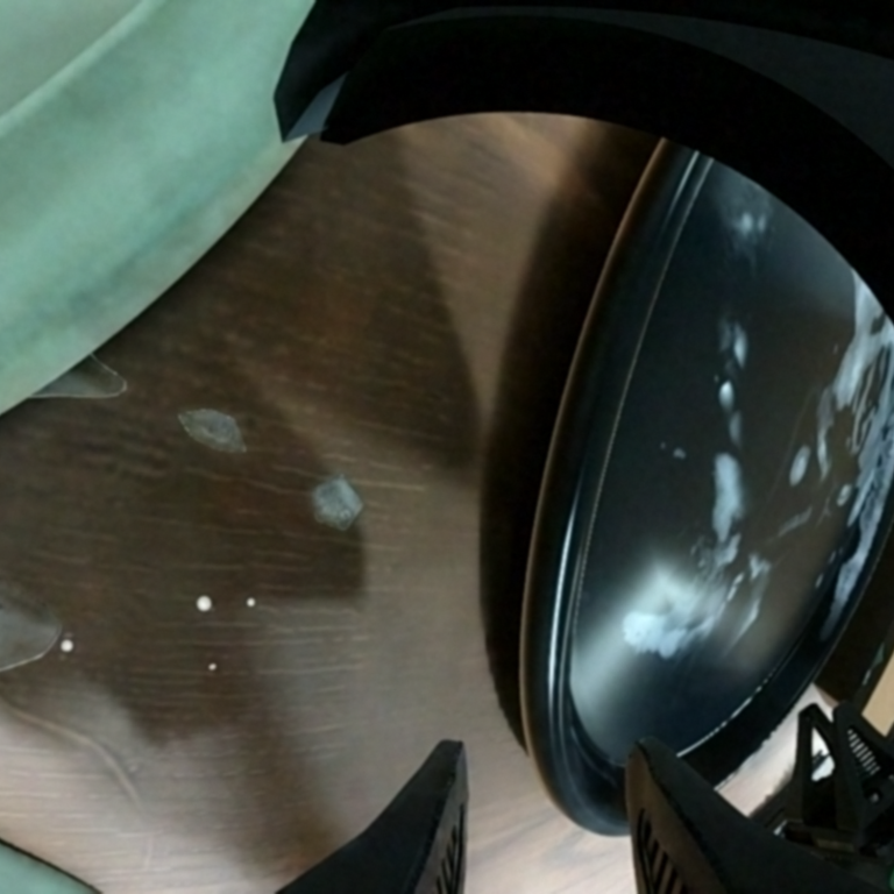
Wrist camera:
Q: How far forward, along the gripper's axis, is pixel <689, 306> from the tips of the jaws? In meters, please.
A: 0.078 meters
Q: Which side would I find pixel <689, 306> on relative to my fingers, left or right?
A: right
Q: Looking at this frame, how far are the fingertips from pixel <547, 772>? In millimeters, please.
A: 50 millimeters
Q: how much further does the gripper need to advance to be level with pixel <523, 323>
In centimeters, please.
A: 4.5 centimeters
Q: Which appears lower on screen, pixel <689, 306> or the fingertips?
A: the fingertips
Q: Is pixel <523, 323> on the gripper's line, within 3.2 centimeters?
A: no
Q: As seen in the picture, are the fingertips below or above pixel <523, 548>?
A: below
